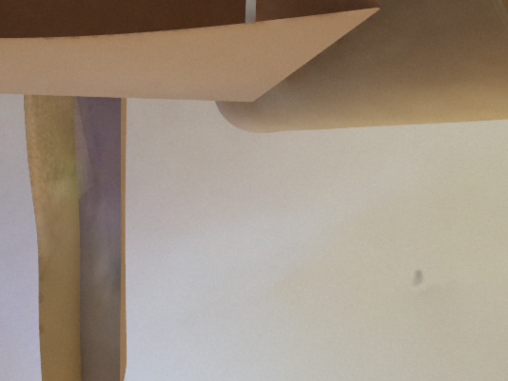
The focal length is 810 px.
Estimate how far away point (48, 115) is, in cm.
56.8
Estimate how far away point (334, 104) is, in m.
0.396
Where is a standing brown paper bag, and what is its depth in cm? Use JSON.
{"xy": [89, 195], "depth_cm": 57.6}
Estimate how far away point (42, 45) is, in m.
0.211
